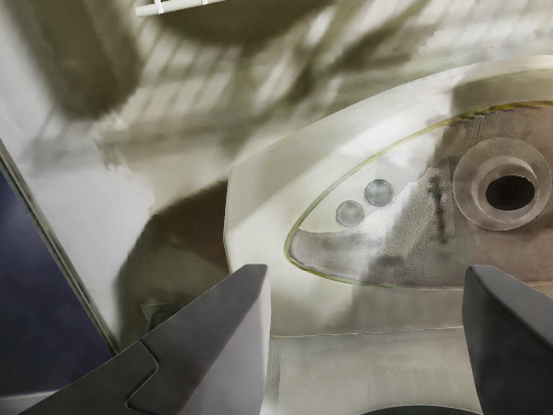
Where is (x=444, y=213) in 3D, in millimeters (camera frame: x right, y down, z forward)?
(124, 4, 475)

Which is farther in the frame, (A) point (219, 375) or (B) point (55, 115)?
(B) point (55, 115)

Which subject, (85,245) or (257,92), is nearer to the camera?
(257,92)

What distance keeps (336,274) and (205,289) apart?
0.52 meters

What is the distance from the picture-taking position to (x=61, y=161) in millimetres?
832

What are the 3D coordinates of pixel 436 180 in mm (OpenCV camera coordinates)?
(116, -20, 468)

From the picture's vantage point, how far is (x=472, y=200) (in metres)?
0.46

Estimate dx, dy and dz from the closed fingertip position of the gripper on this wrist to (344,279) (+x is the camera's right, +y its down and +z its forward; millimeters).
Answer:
(38, 41, 390)

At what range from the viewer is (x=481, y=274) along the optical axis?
0.10 metres

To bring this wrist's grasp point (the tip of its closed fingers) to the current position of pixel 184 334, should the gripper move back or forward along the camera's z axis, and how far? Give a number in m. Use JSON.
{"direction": "back", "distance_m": 0.032}

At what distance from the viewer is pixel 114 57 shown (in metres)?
0.73

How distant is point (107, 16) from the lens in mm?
701

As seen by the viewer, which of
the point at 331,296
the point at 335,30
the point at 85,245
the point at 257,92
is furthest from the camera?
the point at 85,245

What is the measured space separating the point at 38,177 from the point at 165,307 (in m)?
0.29

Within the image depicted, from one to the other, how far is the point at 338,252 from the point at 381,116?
0.355 ft

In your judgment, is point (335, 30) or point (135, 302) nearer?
point (335, 30)

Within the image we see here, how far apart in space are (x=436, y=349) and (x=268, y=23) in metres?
0.40

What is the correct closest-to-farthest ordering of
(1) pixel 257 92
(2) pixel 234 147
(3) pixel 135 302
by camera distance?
(1) pixel 257 92
(2) pixel 234 147
(3) pixel 135 302

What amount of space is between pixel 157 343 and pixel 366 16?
67.1 centimetres

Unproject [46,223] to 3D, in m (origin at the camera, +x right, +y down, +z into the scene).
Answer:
(-0.320, 0.022, 0.896)

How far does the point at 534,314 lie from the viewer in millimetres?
84

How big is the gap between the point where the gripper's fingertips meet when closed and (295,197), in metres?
0.38

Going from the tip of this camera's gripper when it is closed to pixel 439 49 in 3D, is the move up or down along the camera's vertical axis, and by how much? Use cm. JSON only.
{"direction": "up", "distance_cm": 19.3}

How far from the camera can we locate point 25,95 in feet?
2.52

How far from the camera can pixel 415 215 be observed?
47.9 centimetres

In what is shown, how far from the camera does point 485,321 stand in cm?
9.4

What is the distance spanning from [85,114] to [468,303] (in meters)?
0.74
